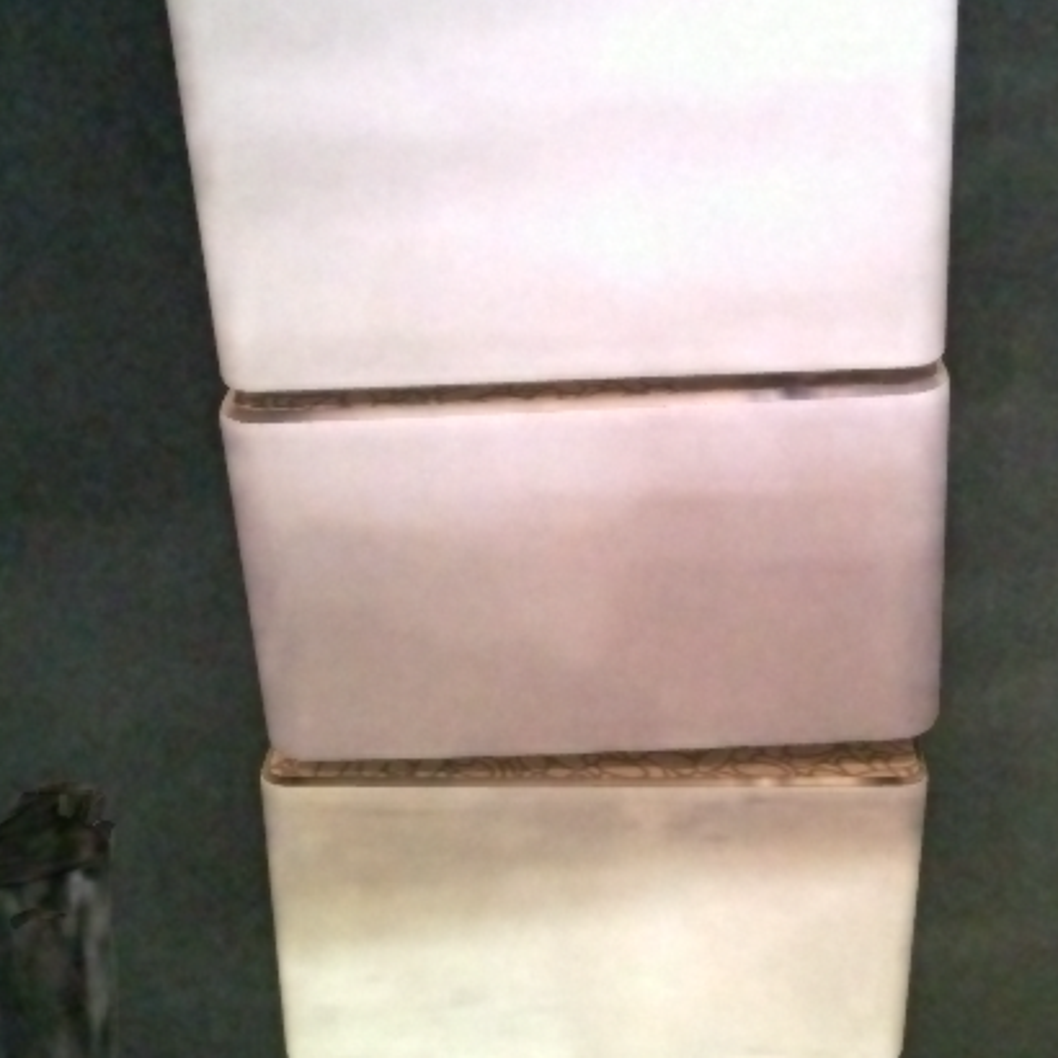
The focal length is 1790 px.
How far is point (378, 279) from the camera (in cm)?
8.7
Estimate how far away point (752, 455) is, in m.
0.09
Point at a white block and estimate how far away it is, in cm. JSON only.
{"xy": [411, 202], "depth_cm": 8.5}
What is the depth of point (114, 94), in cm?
12.1
